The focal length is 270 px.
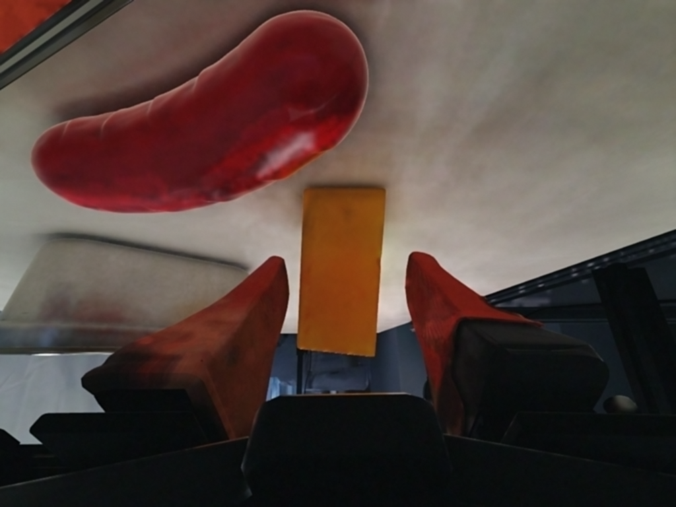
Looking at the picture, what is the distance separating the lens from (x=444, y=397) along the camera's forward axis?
0.260ft

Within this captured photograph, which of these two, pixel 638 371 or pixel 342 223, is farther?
pixel 638 371

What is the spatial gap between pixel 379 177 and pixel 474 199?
0.162ft

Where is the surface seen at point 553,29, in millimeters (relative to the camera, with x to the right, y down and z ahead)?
(47, -49, 60)

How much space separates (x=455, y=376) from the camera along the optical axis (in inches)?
2.85

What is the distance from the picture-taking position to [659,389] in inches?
9.94

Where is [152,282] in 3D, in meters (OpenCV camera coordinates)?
(-0.115, 0.018, 0.169)

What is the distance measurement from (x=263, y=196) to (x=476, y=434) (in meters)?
0.11

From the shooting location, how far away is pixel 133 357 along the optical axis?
0.05 meters

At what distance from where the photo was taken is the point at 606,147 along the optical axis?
9.6 cm

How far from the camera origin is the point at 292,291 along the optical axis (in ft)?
1.03

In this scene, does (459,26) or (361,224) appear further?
(361,224)

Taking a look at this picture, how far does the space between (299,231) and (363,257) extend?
56 millimetres

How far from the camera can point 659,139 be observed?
0.09 metres

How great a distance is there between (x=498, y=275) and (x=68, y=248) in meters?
0.32

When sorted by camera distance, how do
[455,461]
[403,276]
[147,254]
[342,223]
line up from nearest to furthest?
[455,461], [342,223], [147,254], [403,276]

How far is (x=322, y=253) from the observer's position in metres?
0.12
